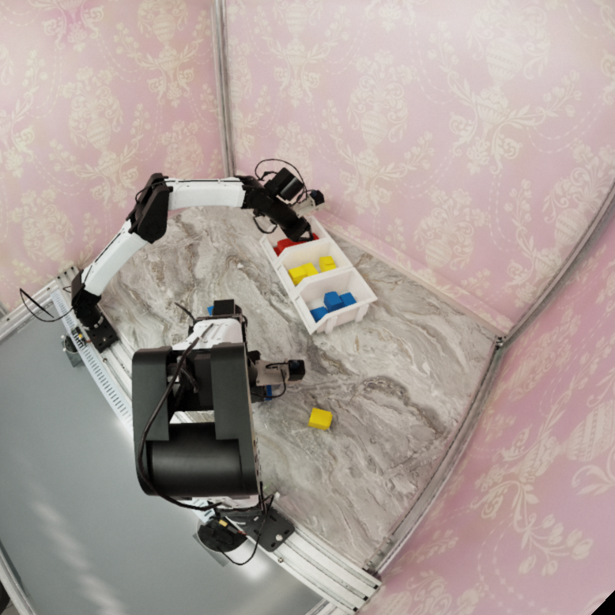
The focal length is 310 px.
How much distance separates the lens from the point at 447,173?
2.209 feet

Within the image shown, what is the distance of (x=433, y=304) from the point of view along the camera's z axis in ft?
2.81

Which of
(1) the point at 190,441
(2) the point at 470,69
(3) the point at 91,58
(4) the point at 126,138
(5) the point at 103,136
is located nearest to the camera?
(1) the point at 190,441

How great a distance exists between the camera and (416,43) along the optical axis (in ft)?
1.62

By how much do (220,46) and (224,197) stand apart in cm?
65.0

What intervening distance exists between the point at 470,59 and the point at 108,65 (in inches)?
36.56

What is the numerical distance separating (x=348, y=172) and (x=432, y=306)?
460 mm

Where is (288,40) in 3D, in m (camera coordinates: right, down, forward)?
(-0.033, -0.756, 0.664)

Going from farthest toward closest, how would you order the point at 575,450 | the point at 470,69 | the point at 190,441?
the point at 470,69 → the point at 575,450 → the point at 190,441

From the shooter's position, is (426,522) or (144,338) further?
(144,338)

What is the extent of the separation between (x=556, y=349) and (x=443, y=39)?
0.67 metres

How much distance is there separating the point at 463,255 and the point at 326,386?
1.655 feet

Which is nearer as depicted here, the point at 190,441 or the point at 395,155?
the point at 190,441

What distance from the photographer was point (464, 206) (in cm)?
69.7

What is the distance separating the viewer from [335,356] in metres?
0.74

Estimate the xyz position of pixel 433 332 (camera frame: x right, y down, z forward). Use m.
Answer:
(0.340, 0.070, 0.799)

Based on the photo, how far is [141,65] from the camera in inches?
25.08

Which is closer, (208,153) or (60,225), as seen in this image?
(60,225)

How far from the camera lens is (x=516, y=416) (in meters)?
0.50

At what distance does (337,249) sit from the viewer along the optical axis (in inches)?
33.41

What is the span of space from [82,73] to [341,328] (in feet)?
3.29

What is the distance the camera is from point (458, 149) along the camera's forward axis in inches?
24.11

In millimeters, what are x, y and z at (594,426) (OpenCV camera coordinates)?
(353, 149, 251)
